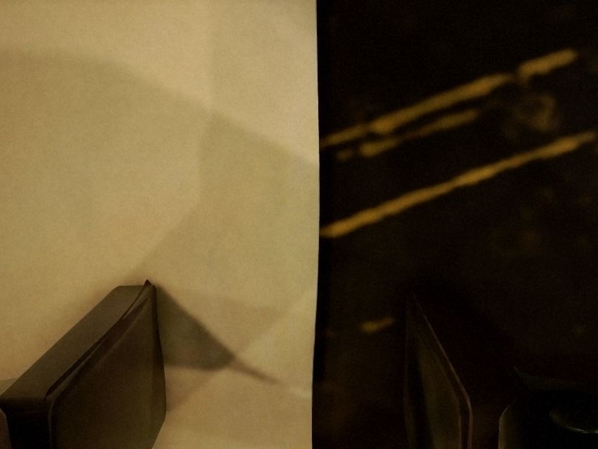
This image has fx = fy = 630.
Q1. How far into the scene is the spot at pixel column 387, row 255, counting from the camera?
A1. 95 mm.

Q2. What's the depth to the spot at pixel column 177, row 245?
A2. 91 mm.

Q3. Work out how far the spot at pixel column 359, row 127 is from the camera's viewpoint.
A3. 91 mm.

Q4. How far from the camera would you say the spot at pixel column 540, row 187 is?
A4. 93 mm.

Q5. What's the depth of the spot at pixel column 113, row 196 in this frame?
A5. 90 mm.

